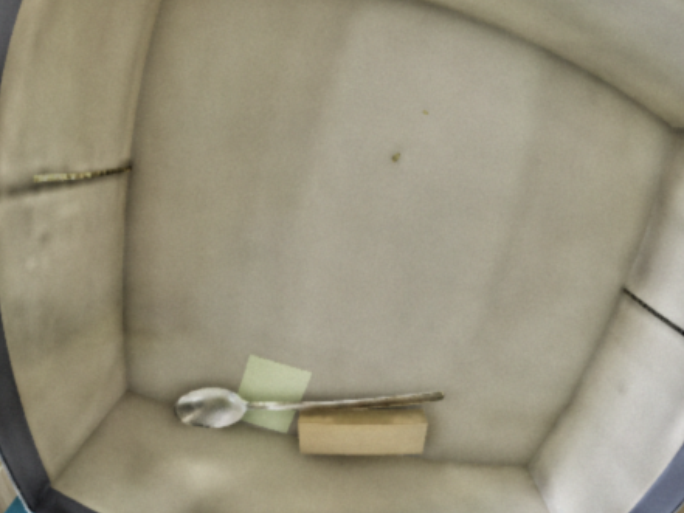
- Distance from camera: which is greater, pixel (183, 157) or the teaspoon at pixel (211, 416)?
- The teaspoon at pixel (211, 416).
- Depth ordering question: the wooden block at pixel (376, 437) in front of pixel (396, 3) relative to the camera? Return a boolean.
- False
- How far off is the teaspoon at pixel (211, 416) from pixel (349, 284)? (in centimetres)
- Roughly 12.1 centimetres.
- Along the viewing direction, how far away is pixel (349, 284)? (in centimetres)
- Roughly 19.0 centimetres.
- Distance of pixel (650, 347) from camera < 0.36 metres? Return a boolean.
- True
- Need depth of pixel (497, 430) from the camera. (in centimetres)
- Roughly 21.3 centimetres.
